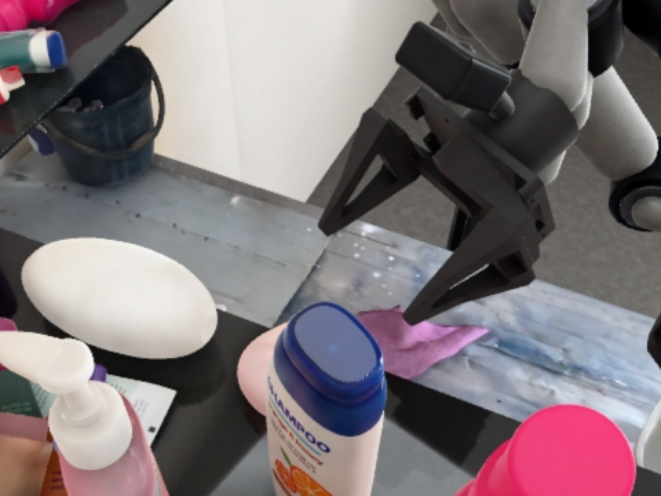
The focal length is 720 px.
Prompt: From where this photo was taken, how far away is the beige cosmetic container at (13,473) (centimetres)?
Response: 36.1

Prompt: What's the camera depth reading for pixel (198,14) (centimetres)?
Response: 136.7

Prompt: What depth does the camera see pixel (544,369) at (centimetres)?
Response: 81.9

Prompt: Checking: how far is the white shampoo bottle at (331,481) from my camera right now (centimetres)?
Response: 31.3

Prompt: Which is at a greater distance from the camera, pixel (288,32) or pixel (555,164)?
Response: pixel (288,32)

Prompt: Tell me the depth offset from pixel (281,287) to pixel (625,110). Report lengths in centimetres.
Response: -32.8

